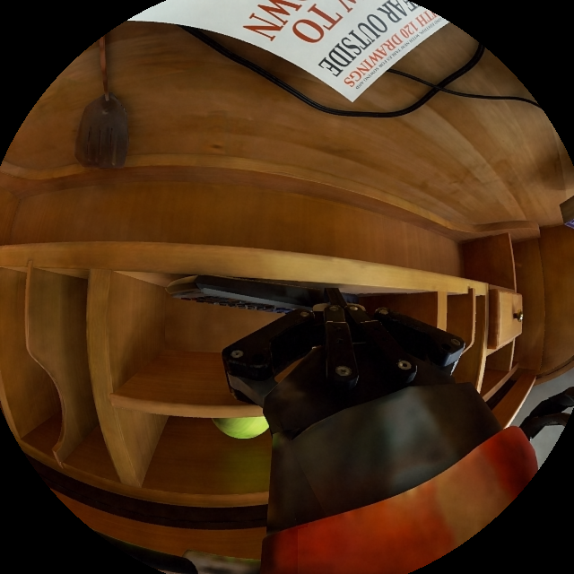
How far is the spatula at pixel x=118, y=155 from me, looking through this camera in cm?
approximately 14.4 cm
How far is the black slab at pixel x=290, y=296 from me, looking through this camera in cm?
approximately 14.6 cm
How far is the surface at x=227, y=388 from me, looking through this camera in cm?
approximately 13.2 cm
How far is the surface at x=145, y=360 from me, looking through this camera in cm?
approximately 15.2 cm
How far is the surface at x=178, y=160 from me, looking through this camera in cm?
approximately 20.1 cm
